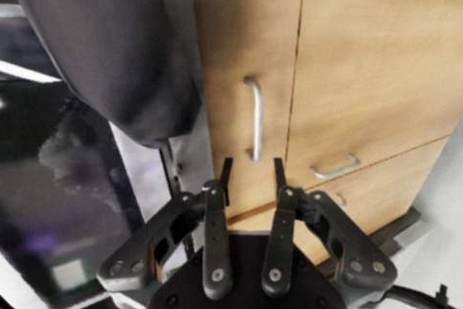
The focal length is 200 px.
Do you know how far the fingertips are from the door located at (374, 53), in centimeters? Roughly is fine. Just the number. 26
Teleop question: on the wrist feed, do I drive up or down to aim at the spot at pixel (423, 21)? up
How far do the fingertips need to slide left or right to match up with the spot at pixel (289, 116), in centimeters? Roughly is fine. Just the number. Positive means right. 5
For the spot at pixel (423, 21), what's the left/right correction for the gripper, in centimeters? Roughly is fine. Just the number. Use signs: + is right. 27
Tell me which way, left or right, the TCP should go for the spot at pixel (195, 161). left
